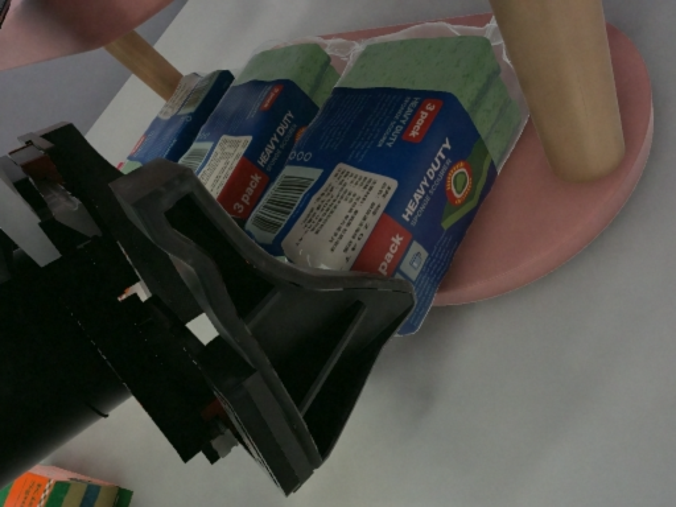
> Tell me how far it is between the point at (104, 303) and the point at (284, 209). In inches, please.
3.9
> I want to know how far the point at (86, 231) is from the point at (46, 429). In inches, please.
2.3
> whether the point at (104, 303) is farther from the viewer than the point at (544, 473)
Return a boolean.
False
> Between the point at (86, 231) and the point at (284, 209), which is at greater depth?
point at (284, 209)
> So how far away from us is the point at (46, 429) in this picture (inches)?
4.6
